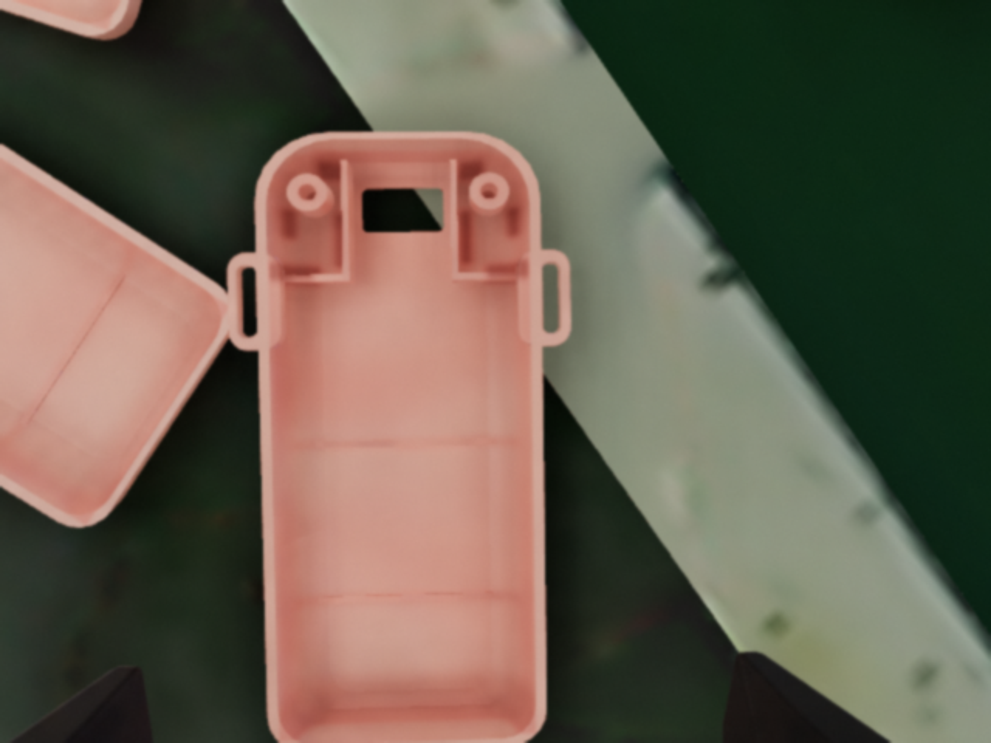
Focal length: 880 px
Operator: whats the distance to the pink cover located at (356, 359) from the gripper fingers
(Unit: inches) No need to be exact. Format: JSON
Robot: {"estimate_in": 2}
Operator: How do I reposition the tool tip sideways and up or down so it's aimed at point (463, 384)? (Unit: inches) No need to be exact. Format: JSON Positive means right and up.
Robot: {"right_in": 0, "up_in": 1}
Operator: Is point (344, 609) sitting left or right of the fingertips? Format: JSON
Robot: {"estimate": "left"}
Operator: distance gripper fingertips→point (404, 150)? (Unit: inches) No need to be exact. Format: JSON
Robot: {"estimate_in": 3}
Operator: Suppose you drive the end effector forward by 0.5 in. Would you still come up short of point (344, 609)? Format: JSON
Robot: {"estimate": true}
